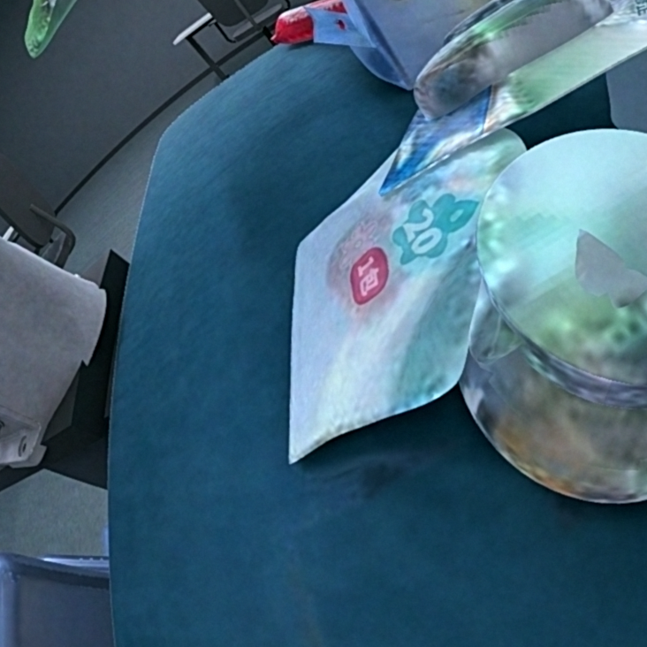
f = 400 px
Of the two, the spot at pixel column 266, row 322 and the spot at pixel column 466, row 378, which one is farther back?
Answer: The spot at pixel column 266, row 322
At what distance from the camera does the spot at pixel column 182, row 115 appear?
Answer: 53.7 centimetres
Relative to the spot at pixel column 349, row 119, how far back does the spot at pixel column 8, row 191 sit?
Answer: 119.6 centimetres
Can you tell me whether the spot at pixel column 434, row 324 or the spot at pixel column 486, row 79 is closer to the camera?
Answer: The spot at pixel column 434, row 324
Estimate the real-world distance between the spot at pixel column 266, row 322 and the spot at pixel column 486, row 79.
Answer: 14.3 centimetres
